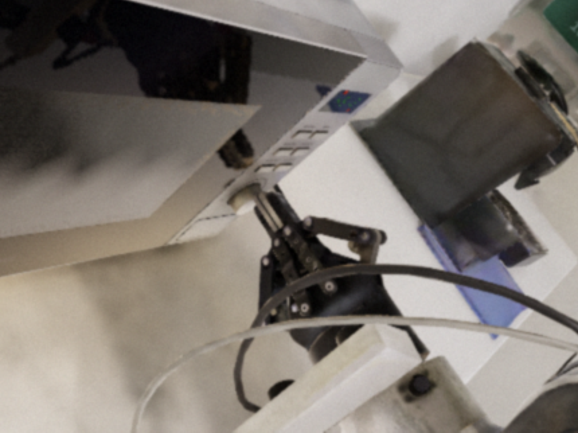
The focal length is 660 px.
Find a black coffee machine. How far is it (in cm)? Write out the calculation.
Position in the image: (452, 120)
Edges: (407, 202), (548, 95)
Span in the image = sqrt((548 - 407)**2 + (202 - 95)**2) = 177 px
Physical span ~ 26.0 cm
Depth = focal length * physical span / span in the image = 660 * 26.0 / 177 = 96.9 cm
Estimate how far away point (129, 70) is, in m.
0.31
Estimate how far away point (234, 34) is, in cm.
33.2
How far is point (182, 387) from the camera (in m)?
0.51
